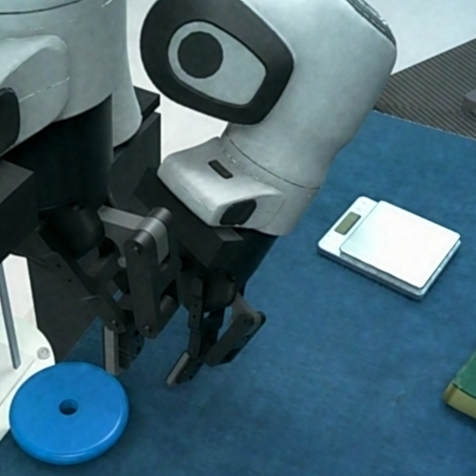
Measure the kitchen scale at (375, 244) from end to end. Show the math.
Real span ~ 12.3 cm
Edge pixels: (339, 219), (442, 269)
Span in the image = sqrt((442 - 339)**2 + (269 - 219)**2) = 114 px
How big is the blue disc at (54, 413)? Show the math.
Real span ~ 10.5 cm
Edge pixels: (8, 413), (128, 413)
Span in the image = 128 - 8 = 120 px
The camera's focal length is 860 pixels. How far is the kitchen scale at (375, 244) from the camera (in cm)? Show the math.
Depth = focal length * real span / span in the image = 860 * 12.3 / 114 = 92.8 cm
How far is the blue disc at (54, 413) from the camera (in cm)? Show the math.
Depth = focal length * real span / span in the image = 860 * 10.5 / 120 = 75.2 cm
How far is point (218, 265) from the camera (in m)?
0.633
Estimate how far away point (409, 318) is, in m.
0.871
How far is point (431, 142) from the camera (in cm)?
107.7
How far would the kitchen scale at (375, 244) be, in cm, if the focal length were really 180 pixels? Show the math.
Depth = focal length * real span / span in the image = 180 * 12.3 / 114 = 19.4 cm
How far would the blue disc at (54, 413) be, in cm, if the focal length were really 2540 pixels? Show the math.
Depth = focal length * real span / span in the image = 2540 * 10.5 / 120 = 222.2 cm
